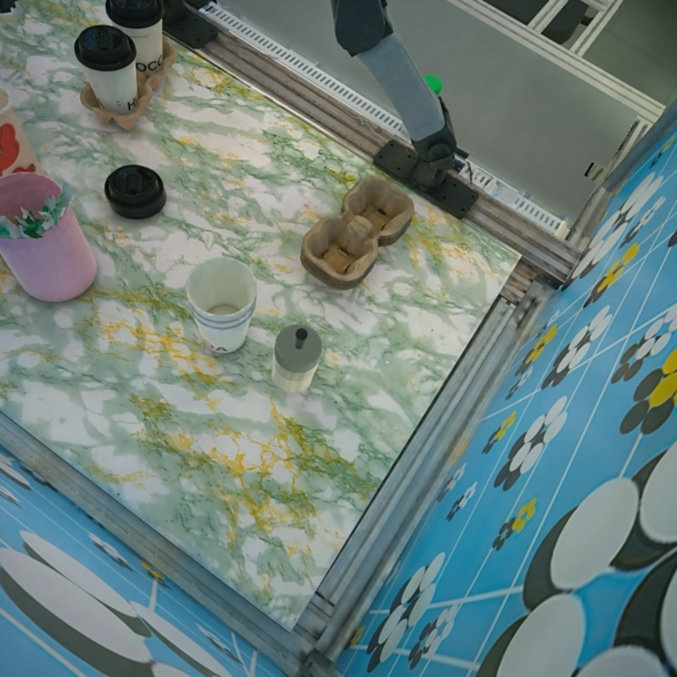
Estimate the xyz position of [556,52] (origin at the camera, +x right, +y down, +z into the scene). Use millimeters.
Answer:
(499, -655, 1247)

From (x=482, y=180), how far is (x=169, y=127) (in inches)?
22.91

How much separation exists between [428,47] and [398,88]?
0.481 m

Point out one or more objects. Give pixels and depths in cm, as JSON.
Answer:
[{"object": "cup carrier", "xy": [393, 203], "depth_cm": 90.6}, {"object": "paper cup", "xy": [221, 285], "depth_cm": 75.1}, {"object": "black cup lid", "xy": [100, 51], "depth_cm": 81.4}]

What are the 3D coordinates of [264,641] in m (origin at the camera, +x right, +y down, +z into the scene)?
(-0.091, 0.373, 0.669)

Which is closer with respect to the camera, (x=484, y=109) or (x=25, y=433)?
(x=25, y=433)

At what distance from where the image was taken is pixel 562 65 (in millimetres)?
1231

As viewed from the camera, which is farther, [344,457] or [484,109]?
[484,109]

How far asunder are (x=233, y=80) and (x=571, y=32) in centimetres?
133.2

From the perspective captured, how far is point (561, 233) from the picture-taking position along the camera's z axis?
3.300 feet

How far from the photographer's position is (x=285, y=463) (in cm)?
74.7

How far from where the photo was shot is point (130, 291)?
819 mm

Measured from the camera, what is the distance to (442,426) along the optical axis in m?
0.825

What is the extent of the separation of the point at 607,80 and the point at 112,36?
3.418 ft

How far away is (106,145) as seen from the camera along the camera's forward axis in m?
0.927

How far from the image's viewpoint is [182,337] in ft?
2.628

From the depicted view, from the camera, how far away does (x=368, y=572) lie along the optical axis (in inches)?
29.27

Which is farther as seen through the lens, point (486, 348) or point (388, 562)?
point (486, 348)
